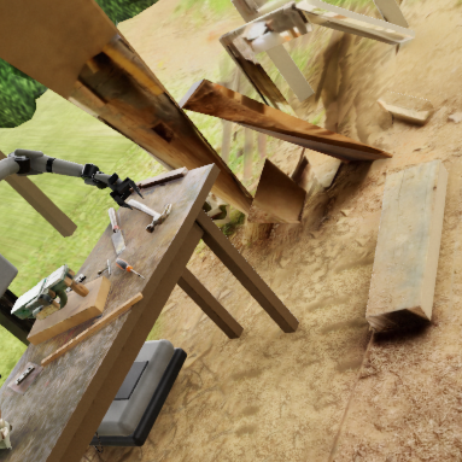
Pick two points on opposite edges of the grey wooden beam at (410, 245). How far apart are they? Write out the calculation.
Physical size ≈ 26.5 cm
Opposite edges: (377, 241), (438, 249)
Apparent size = √((438 − 377)² + (249 − 241)²) = 62 px
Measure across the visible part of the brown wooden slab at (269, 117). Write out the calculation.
Physical size ≈ 105.4 cm
Opposite edges: (187, 91), (391, 157)
Apparent size = √((391 − 187)² + (157 − 91)²) = 214 px
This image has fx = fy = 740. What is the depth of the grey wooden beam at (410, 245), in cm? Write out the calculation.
Depth = focal length × physical size ÷ apparent size = 740 × 26.5 ÷ 62 = 316.3 cm
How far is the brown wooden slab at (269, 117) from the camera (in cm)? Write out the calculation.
Depth = focal length × physical size ÷ apparent size = 740 × 105.4 ÷ 214 = 364.5 cm
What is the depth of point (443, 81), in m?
3.87
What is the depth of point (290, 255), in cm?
356.2
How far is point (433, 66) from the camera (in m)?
4.04
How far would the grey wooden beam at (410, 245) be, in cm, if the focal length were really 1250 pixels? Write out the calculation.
Depth = focal length × physical size ÷ apparent size = 1250 × 26.5 ÷ 62 = 534.3 cm
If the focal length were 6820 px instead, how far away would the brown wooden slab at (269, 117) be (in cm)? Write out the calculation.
Depth = focal length × physical size ÷ apparent size = 6820 × 105.4 ÷ 214 = 3359.0 cm
